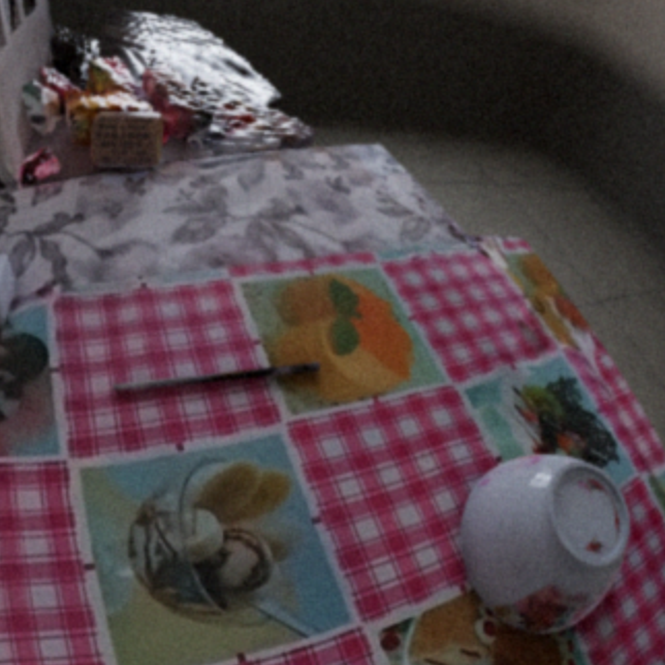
### Of the bowl at pixel (x=556, y=542) and the surface at (x=135, y=157), which has the smaller depth?
The bowl at pixel (x=556, y=542)

### Of the surface at (x=467, y=517) and the surface at (x=550, y=527), which has the smaller depth?
The surface at (x=550, y=527)

### Of the surface at (x=540, y=577) and the surface at (x=193, y=104), which has the smaller depth?
The surface at (x=540, y=577)

